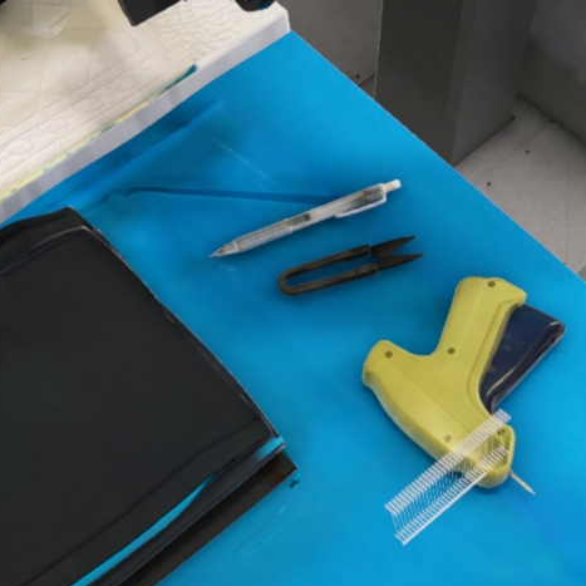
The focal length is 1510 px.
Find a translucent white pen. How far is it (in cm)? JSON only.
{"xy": [336, 210], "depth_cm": 105.7}
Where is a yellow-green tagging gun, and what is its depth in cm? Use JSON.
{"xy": [510, 333], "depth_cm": 100.5}
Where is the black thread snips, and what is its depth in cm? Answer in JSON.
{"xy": [377, 252], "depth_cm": 104.6}
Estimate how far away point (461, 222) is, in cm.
106.9
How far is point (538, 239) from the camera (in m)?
1.662
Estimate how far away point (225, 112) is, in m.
1.105
